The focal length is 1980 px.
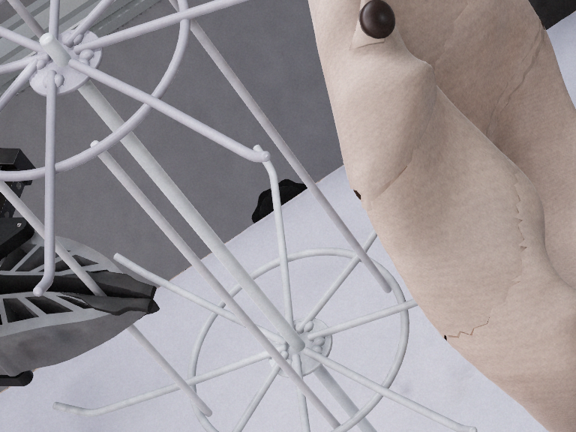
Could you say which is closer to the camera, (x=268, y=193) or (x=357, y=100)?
(x=357, y=100)

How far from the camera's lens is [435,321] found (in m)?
0.69

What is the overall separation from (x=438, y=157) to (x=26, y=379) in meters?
0.21

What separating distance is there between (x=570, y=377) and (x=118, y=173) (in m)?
0.18

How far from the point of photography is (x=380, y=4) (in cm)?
64.8

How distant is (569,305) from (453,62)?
0.392 feet

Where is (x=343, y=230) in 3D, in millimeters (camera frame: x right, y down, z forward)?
(23, 6, 803)

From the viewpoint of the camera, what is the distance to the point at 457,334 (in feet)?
2.29

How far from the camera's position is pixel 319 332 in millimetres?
832

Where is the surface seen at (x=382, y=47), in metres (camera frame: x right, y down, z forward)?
(0.031, -0.055, 0.651)

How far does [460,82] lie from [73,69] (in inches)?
6.55

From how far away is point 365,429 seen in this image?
34.75 inches

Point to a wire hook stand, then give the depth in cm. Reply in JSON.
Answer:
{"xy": [294, 352], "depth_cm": 83.6}

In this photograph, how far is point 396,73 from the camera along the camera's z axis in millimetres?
651

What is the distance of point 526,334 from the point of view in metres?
0.70

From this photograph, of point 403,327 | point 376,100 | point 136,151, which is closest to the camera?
point 376,100

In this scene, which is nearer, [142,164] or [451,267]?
[451,267]

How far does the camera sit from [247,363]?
84.1 centimetres
